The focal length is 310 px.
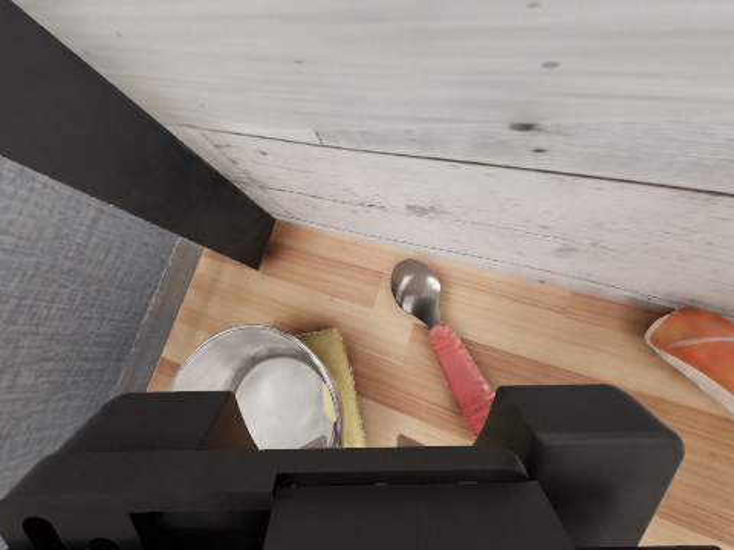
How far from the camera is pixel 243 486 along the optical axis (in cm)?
3.2

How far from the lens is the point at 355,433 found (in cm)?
19.9

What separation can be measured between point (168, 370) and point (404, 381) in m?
0.196

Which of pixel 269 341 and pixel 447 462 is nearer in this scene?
pixel 447 462

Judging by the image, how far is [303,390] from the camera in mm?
213

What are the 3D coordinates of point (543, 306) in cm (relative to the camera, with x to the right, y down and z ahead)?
(11.3, 2.2, 20.4)

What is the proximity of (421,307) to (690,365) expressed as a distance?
0.139m

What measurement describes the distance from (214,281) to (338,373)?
0.453ft

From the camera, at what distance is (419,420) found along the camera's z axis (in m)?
0.203

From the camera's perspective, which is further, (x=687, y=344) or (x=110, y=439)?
(x=687, y=344)

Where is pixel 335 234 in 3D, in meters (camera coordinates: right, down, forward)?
(-0.026, -0.031, 0.247)

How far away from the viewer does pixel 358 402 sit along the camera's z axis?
0.700 ft

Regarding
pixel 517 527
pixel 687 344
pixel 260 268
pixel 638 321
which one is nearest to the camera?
pixel 517 527

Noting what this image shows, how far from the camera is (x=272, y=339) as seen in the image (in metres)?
0.205

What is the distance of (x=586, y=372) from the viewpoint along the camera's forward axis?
0.625 feet

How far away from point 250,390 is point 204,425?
20.3 cm

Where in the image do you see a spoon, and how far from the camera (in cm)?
(419, 294), 20.5 cm

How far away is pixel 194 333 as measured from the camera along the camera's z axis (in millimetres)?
253
